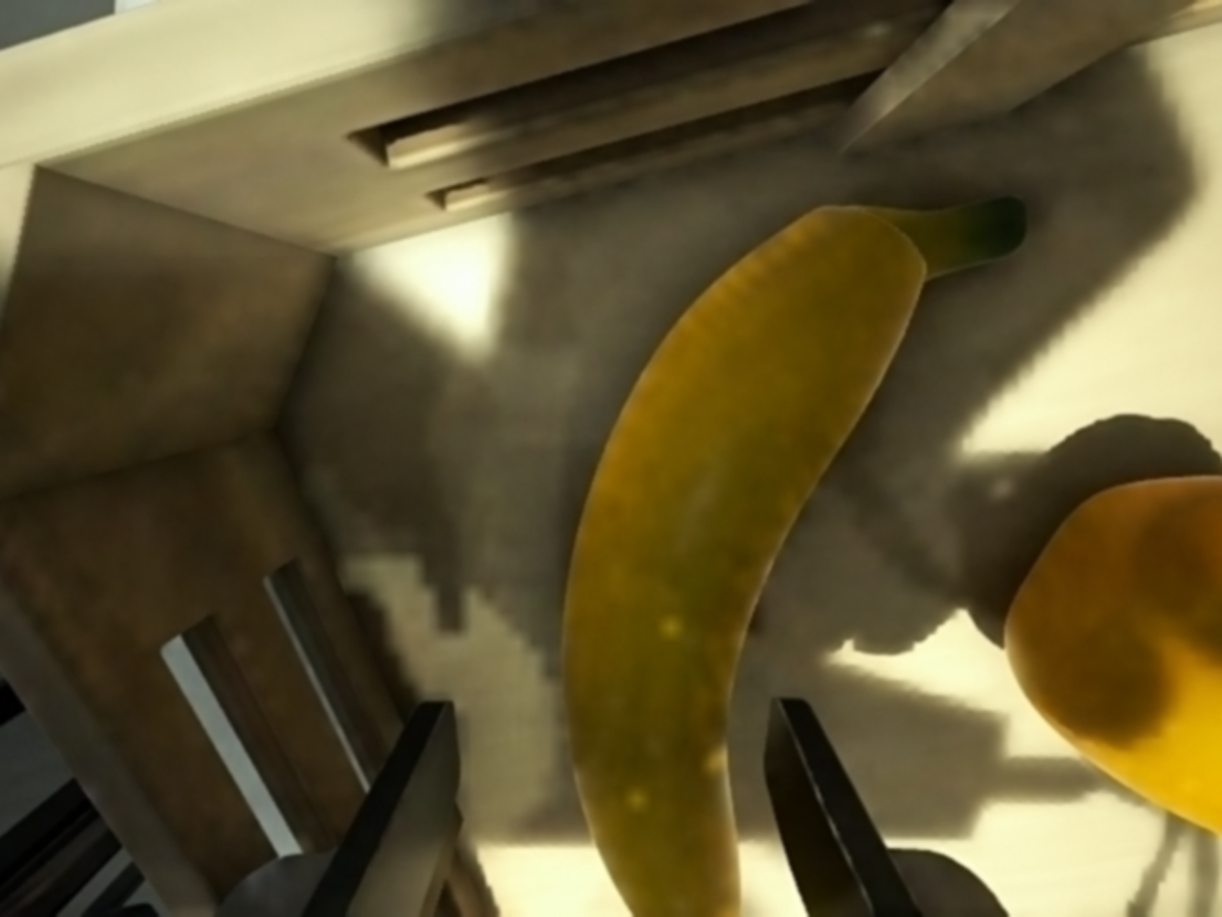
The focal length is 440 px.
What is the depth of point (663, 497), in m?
0.064
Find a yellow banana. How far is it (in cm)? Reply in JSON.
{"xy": [753, 428], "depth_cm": 6.0}
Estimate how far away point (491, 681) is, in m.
0.113
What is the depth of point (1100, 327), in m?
0.090
